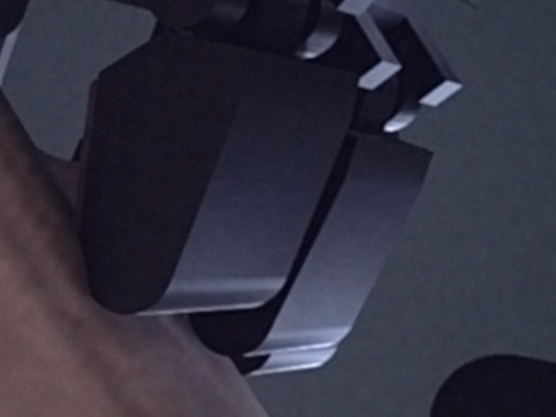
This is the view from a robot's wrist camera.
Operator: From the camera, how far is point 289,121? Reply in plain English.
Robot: I'd say 6.2 in.
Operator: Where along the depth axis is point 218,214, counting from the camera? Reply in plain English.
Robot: It's roughly 6.0 in from the lens.
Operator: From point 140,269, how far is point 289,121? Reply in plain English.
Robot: approx 0.9 in
